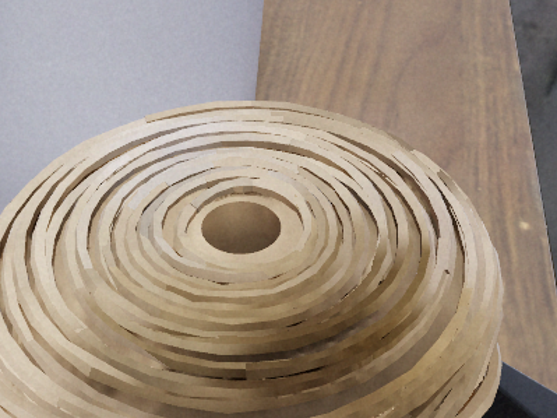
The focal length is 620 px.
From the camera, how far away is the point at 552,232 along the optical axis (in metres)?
0.947

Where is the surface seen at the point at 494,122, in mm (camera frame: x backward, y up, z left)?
(-282, 39, -98)

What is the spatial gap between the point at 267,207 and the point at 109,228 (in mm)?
20

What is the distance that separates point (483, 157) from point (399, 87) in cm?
5.8

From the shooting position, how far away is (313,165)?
83mm

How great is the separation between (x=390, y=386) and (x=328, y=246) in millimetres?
19

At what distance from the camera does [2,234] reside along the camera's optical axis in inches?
3.00

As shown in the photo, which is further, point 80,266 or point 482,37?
point 482,37

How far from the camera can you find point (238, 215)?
0.268ft

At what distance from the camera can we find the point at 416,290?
0.070m

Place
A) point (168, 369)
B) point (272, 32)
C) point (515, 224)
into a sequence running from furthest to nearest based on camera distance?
point (272, 32)
point (515, 224)
point (168, 369)

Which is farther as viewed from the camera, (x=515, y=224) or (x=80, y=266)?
(x=515, y=224)

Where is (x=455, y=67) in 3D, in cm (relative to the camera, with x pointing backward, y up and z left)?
(-31.3, 7.1, -8.9)

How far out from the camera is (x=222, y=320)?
0.066 metres

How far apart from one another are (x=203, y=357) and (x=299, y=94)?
0.783 feet

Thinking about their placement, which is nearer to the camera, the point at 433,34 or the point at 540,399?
the point at 540,399

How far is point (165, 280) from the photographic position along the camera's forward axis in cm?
6.8

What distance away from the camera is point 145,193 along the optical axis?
0.079m

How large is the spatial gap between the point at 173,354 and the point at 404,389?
0.078 feet

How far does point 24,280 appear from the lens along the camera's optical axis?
6.9 cm

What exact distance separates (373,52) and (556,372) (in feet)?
0.614

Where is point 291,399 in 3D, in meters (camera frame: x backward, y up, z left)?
(-0.061, -0.019, -0.001)

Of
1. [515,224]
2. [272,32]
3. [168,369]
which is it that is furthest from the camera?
[272,32]
